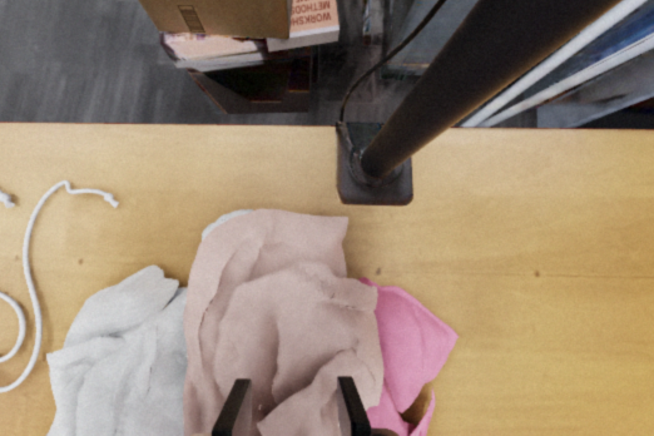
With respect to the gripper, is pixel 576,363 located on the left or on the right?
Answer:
Right
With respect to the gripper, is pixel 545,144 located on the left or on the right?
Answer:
Right
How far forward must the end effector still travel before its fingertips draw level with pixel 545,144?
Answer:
12.0 centimetres
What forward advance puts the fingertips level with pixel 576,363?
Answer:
11.9 centimetres
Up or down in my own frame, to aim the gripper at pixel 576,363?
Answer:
Down
